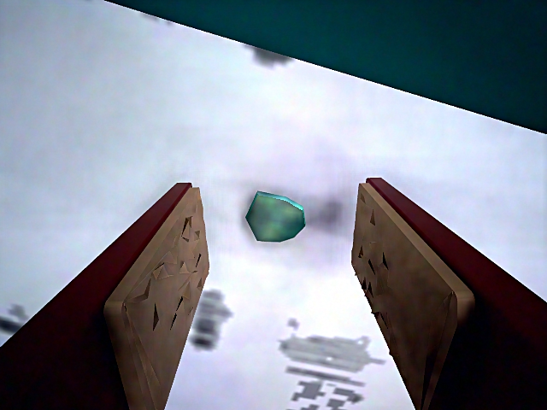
The range from the camera to point <424, 313> is 3.8 cm.
Along the camera's viewing axis, point <315, 51> is 6.7 cm out.
The camera is separated from point <202, 60> by 6.5 cm.
The direct distance between point <85, 240> and point <202, 60> works out to 5.9 cm.
From where the picture was taken, point <85, 240> is about 8.3 cm away.
distance from point <274, 224> to point <424, 313> is roughly 4.4 cm
